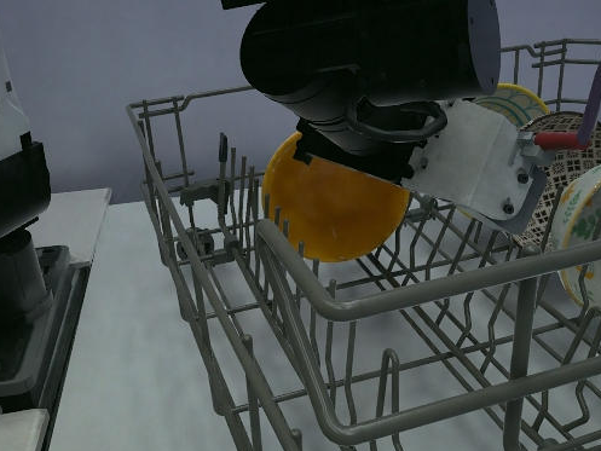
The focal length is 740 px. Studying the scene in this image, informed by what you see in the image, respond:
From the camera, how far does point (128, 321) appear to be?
0.621 metres

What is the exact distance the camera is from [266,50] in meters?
0.364

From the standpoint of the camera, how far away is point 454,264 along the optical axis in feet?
1.641

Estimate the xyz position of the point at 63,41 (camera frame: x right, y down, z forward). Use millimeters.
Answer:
(-253, -196, 789)

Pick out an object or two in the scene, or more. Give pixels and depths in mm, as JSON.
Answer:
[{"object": "grey metal dish rack", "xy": [406, 296], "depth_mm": 169}]

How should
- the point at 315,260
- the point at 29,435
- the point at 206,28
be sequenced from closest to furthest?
the point at 315,260 → the point at 29,435 → the point at 206,28

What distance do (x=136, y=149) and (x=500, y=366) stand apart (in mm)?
522

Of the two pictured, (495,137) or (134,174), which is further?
(134,174)

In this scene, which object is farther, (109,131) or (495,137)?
(109,131)

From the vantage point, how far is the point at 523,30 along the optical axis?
84.3cm

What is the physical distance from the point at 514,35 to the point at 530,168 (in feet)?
1.601

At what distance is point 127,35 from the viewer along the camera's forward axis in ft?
2.604

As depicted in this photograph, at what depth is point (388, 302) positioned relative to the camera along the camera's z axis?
6.60 inches

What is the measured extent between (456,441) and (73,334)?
0.362 metres

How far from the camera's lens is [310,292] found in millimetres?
173

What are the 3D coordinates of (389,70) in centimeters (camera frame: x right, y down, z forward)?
(4.1, -7.1, 33.9)

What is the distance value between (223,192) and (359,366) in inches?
8.10

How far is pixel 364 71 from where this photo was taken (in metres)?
0.345
